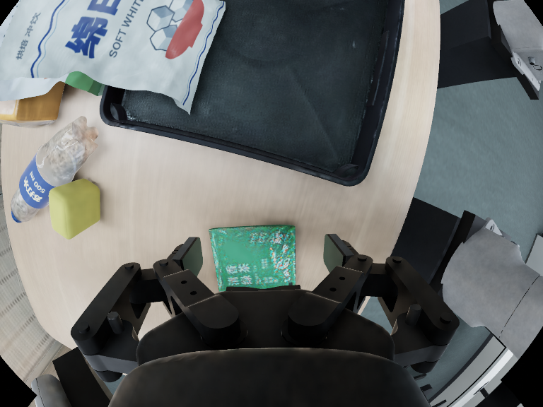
Tell me the distance between the camera and the surface at 307,19. I need it in inches. Answer in a sentence. Measured from the camera, the surface at 307,19 is 7.2 inches away.
What margin of depth does the surface at 448,242 have over the clear bottle located at 67,149 (inches)? Answer in a sentence. The distance from the camera to the surface at 448,242 exceeds that to the clear bottle located at 67,149 by 5.0 inches.
Say whether the surface at 401,166 sits closer to the lens than the yellow sponge located at 78,203 does. Write 1 for yes and 0 for no. 0
Figure out whether the surface at 355,310 or the surface at 73,235 is nearer the camera. Answer in a sentence. Comparing how far the surface at 73,235 and the surface at 355,310 are from the camera, the nearer is the surface at 355,310.
